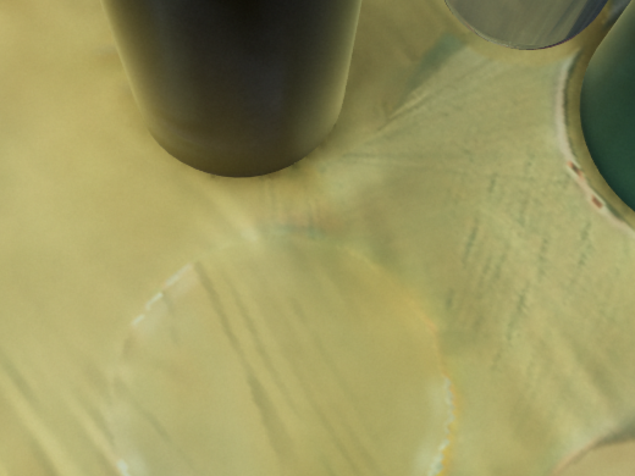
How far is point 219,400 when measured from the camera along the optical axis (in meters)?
0.265

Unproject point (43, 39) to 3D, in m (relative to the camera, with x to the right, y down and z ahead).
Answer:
(-0.100, -0.073, 0.300)

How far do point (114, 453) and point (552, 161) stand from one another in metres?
0.179

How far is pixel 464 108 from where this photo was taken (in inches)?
11.83

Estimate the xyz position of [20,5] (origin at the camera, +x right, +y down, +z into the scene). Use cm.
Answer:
(-11.0, -8.6, 30.4)

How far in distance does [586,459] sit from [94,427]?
0.510ft

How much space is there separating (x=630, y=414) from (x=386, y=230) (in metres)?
0.099

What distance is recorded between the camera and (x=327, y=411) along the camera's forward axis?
0.870 feet

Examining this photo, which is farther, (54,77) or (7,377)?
(54,77)

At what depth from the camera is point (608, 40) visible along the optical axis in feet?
0.922

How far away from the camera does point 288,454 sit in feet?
0.856

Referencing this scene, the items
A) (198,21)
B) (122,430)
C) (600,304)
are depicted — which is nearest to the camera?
(198,21)

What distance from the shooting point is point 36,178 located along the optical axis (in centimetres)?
28.4

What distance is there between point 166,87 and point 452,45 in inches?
4.96

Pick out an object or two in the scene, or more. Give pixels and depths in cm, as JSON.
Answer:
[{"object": "tumbler", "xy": [197, 18], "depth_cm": 18.8}]

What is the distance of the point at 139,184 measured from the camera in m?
0.285

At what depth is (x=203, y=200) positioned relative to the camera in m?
0.284

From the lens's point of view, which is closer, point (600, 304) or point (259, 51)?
point (259, 51)
